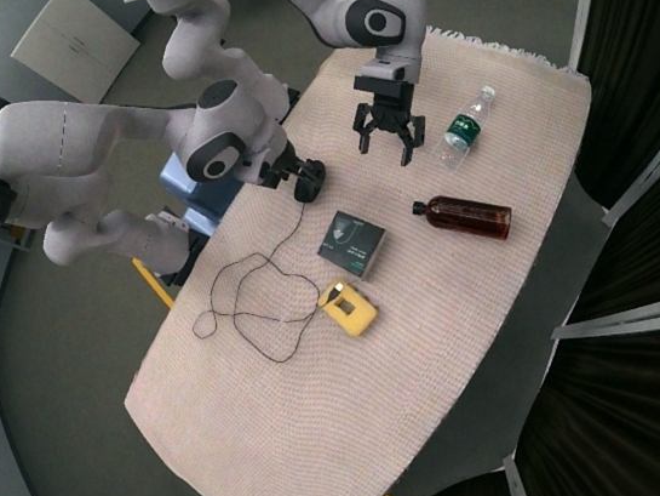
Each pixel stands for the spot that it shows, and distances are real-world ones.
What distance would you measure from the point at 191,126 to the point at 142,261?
491mm

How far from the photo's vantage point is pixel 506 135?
0.684 metres

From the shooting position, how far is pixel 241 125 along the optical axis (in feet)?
1.779

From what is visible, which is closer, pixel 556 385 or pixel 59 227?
pixel 59 227

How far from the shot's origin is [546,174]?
2.073ft

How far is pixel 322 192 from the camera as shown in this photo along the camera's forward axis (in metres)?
0.823

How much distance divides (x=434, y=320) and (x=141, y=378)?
0.836m

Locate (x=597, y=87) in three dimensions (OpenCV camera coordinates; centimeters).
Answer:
(79.2, -45.7, 75.8)

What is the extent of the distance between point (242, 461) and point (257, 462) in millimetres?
42

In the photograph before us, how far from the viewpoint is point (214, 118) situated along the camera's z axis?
0.512 meters

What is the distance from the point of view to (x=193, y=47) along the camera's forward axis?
2.000 feet

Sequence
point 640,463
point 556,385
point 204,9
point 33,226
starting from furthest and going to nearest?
point 556,385 → point 204,9 → point 33,226 → point 640,463

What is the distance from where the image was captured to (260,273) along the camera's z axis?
0.831 metres

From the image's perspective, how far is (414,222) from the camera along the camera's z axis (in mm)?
720

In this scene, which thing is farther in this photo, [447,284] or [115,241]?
[115,241]

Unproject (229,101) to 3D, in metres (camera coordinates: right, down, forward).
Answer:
(-0.155, -0.226, 0.501)

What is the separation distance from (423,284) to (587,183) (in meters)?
0.938
